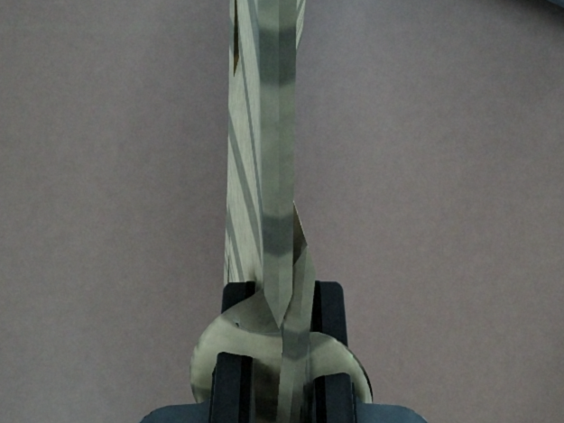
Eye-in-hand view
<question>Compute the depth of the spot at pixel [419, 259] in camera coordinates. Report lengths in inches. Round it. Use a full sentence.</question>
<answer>Looking through the camera, the spot at pixel [419, 259] is about 19 inches away.</answer>
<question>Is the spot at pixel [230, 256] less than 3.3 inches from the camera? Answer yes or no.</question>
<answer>No</answer>
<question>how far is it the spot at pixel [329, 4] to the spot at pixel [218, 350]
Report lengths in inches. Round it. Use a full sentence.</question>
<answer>The estimated distance from the spot at pixel [218, 350] to the spot at pixel [329, 4] is 16 inches.</answer>
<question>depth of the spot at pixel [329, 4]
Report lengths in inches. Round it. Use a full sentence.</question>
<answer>The camera is separated from the spot at pixel [329, 4] by 19 inches.</answer>
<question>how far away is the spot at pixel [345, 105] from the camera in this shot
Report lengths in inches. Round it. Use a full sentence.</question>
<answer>The depth at the spot at pixel [345, 105] is 19 inches.</answer>
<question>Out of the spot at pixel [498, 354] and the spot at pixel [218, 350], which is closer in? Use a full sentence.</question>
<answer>Looking at the spot at pixel [498, 354] and the spot at pixel [218, 350], the camera sits closer to the spot at pixel [218, 350].</answer>
